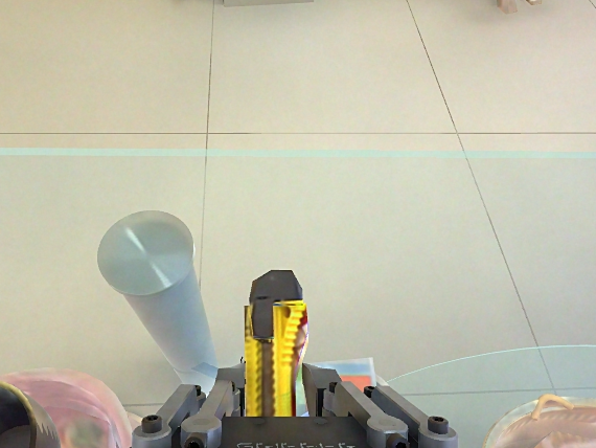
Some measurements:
Question: Need depth of pixel (137,88) from the camera. (in m)
Answer: 0.980 metres

Question: Range to pixel (529,74) (m)?
Answer: 1.149 metres

Question: Compute the depth of pixel (220,35) in camera coordinates. (in m)
Answer: 1.120 metres

